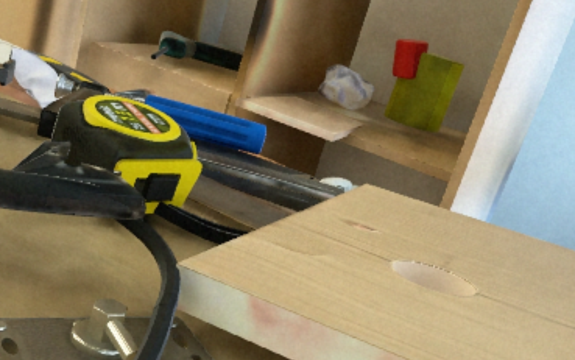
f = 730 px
1. How far is point x=533, y=81 away from the metal plate at pixel x=58, y=354? Answer in a sentence.
They're about 1.323 metres apart.
2. I want to know how far point x=35, y=134 is from point x=349, y=17. Tell me briefly.
Straight line: 1.290 metres.
3. Quick one: depth of point x=349, y=253? Answer in a sentence.
Its depth is about 0.337 metres.
